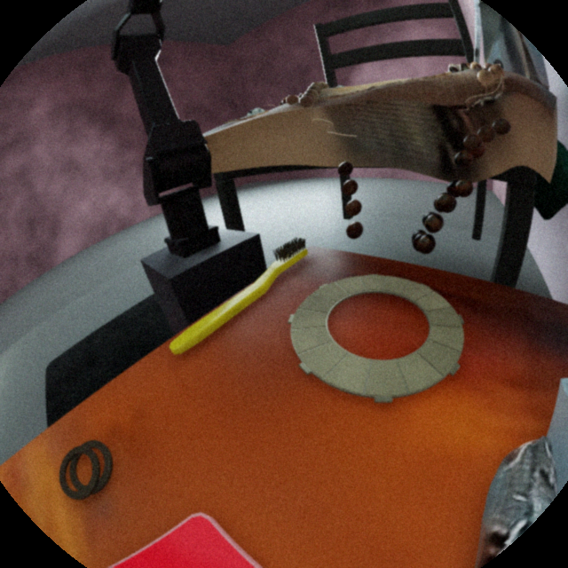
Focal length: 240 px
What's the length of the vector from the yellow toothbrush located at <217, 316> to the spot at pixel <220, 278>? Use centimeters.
15.0
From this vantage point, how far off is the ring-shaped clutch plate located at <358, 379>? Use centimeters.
9.9
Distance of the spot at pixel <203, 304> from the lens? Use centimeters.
28.4
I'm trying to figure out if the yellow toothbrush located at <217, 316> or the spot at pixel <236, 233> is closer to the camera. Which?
yellow toothbrush located at <217, 316>
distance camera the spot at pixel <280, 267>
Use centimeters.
18.9
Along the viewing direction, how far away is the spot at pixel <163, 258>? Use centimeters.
30.8
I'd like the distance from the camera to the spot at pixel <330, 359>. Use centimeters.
11.2
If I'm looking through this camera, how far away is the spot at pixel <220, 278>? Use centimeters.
29.4
